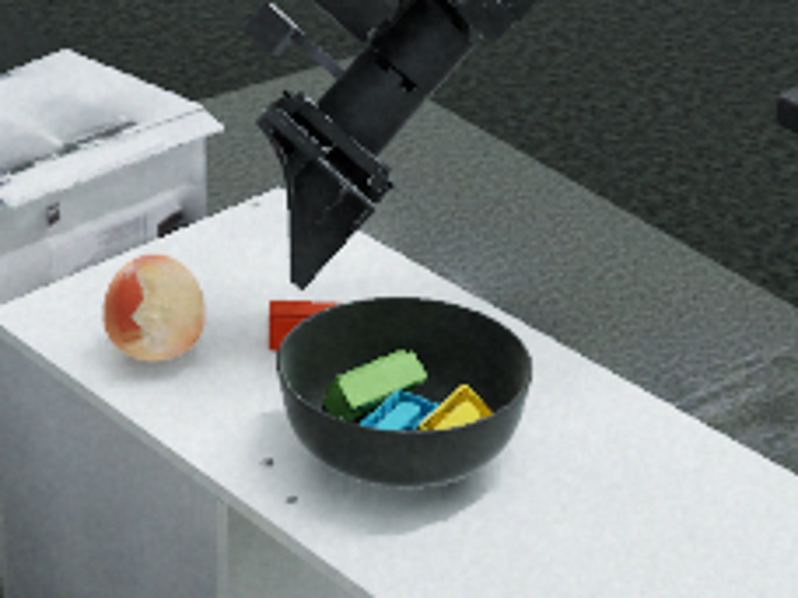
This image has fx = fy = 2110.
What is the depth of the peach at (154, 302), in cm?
147.1
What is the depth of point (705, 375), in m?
2.792
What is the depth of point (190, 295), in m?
1.465
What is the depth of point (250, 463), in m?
1.385
